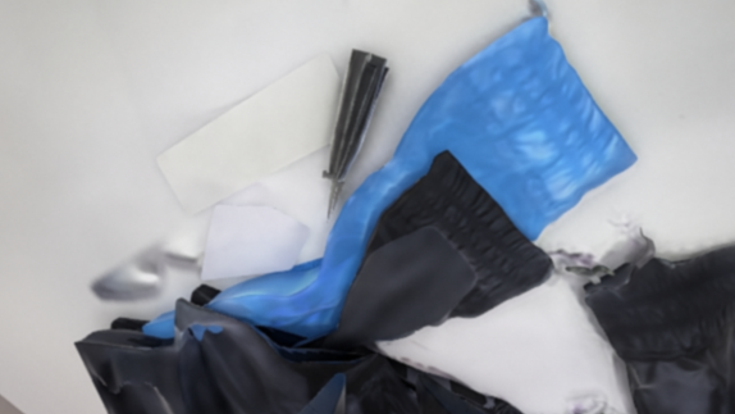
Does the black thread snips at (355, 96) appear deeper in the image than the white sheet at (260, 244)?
no

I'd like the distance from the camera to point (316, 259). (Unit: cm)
The depth is 25 cm.

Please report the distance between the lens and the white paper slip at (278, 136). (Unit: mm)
The camera is 221 mm from the white paper slip at (278, 136).

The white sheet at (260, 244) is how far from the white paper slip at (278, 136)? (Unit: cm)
About 9 cm.

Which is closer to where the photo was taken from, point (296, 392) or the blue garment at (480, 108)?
That would be the blue garment at (480, 108).

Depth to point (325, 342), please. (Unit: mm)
About 242 mm from the camera.

